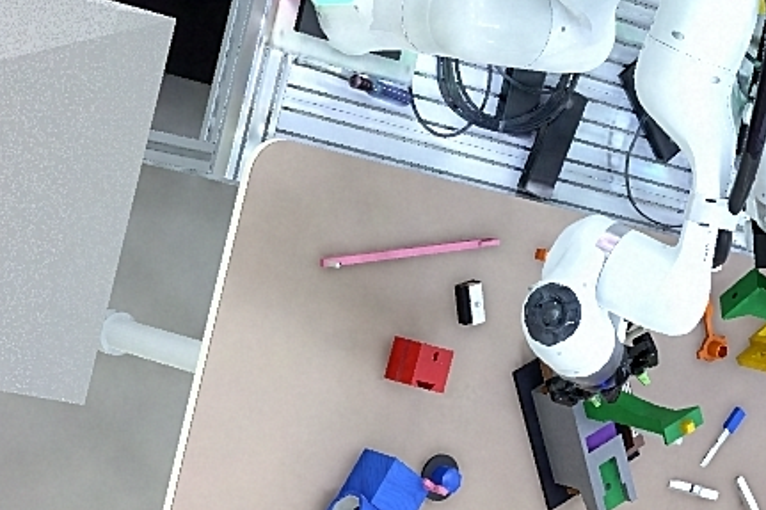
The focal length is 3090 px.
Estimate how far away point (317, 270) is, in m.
3.87
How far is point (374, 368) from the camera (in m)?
3.95
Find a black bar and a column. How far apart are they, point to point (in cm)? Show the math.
Black bar: pixel (557, 132), depth ≈ 428.3 cm
Column: pixel (759, 295), depth ≈ 402.7 cm
Offset in the image plane ≈ 34.4 cm
Depth offset = 428.3 − 402.7 = 25.6 cm
Total distance = √(offset in the image plane² + depth offset²) = √(34.4² + 25.6²) = 42.9 cm
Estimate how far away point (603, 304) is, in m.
3.49
